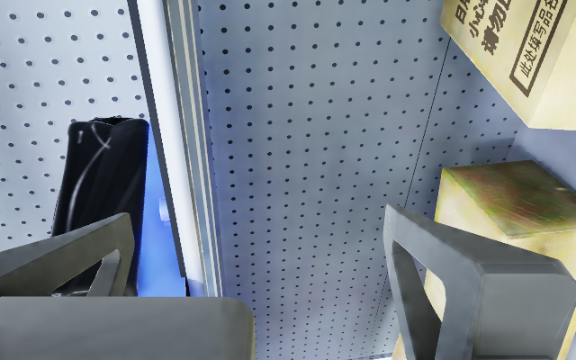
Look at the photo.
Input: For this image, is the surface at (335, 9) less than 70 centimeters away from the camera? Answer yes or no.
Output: Yes
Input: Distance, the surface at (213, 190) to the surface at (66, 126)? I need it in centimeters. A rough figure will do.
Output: Straight line: 20 centimeters.
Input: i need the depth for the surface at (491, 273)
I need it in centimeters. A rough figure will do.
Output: 10 centimeters, roughly.
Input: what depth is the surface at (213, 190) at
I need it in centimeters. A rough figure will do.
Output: Close to 67 centimeters.
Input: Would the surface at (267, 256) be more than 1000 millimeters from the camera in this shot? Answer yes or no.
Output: No
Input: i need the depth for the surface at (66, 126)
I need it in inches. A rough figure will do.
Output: 23 inches from the camera.
